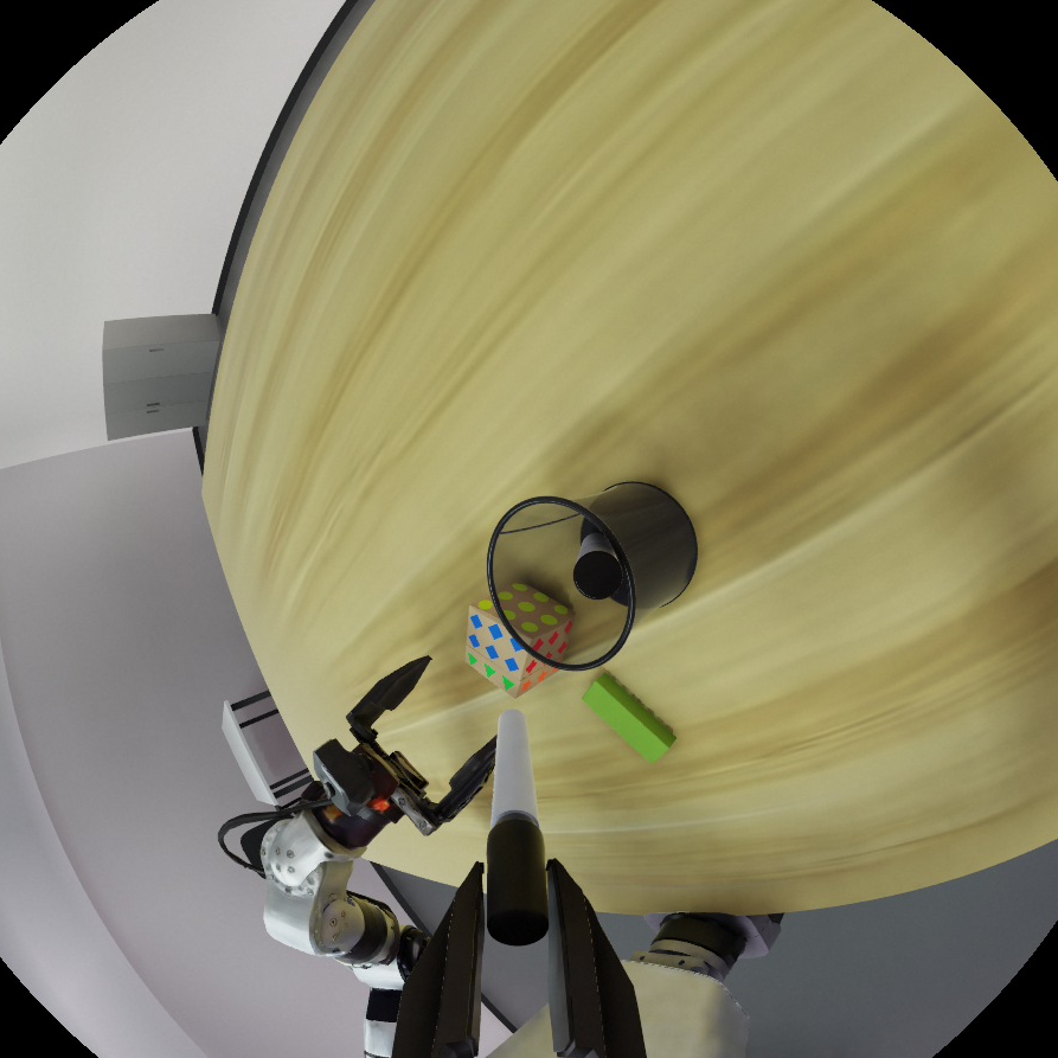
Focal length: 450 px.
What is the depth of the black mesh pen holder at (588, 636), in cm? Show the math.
Physical size ≈ 12.2 cm
Edge pixels: (508, 632), (662, 489)
Apparent size = sqrt((662 - 508)^2 + (632 - 489)^2) = 210 px
Distance from the camera = focal length * physical size / apparent size = 450 * 12.2 / 210 = 26.1 cm
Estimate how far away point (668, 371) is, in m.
0.239
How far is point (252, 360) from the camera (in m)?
0.676
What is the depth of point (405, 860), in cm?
74.2
